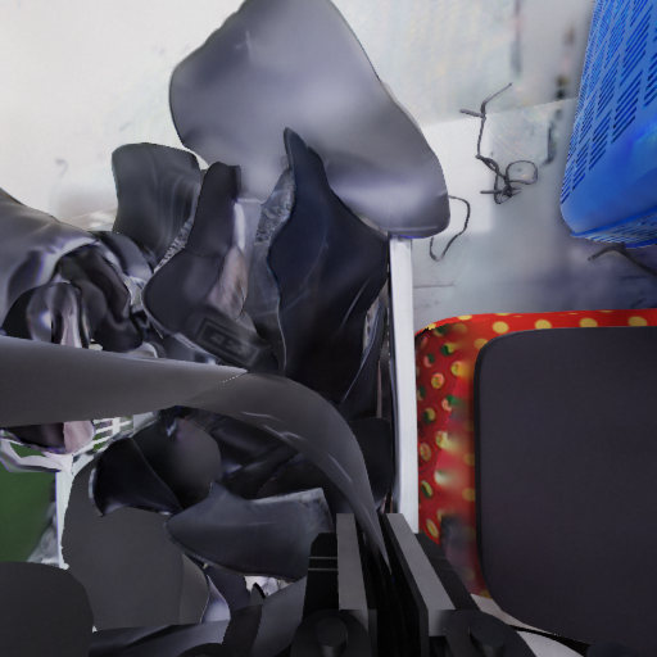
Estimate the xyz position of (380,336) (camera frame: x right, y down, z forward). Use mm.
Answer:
(48, 8, 260)

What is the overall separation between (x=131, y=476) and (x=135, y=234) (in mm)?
208

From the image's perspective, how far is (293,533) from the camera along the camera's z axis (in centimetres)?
18.4

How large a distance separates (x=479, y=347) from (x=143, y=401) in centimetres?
31.9

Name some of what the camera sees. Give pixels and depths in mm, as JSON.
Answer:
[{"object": "grey curved sheet", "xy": [347, 131], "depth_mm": 229}]

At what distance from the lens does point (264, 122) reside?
240 millimetres

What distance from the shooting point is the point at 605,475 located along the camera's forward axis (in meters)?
0.221

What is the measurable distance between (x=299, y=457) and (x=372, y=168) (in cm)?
27.7

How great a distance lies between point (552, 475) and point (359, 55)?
374 millimetres

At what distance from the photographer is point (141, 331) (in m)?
0.289

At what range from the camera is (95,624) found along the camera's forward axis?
26.2cm

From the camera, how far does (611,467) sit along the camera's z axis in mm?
220

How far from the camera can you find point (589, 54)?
37.1 centimetres

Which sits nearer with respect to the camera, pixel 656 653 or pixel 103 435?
pixel 656 653

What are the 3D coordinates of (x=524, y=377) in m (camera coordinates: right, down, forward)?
(0.166, 0.042, 0.236)

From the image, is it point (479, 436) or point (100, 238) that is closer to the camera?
point (100, 238)

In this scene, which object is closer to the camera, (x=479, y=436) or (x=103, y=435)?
(x=479, y=436)

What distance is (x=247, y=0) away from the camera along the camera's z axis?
22.9 centimetres
